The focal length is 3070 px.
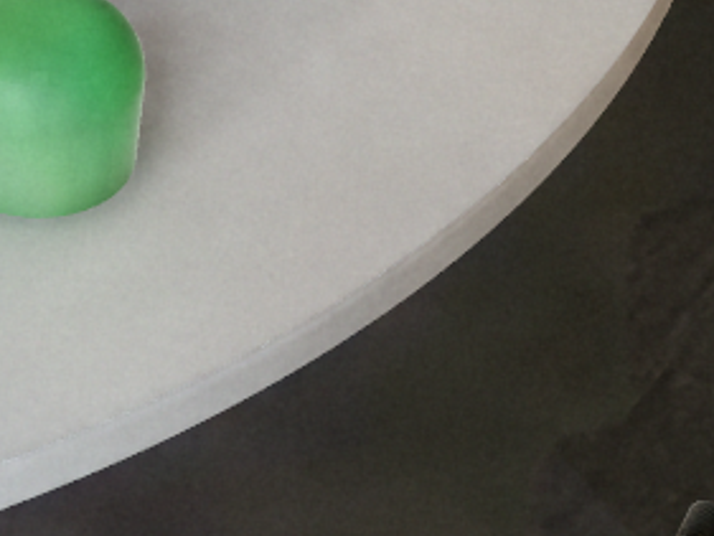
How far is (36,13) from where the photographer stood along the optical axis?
0.879 meters

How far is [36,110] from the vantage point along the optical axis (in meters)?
0.865

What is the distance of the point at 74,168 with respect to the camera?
881 millimetres

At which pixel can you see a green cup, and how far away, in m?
[41,49], 0.868 m

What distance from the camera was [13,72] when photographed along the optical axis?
86.4 cm

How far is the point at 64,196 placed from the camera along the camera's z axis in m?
0.887

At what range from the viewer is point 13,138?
34.24 inches
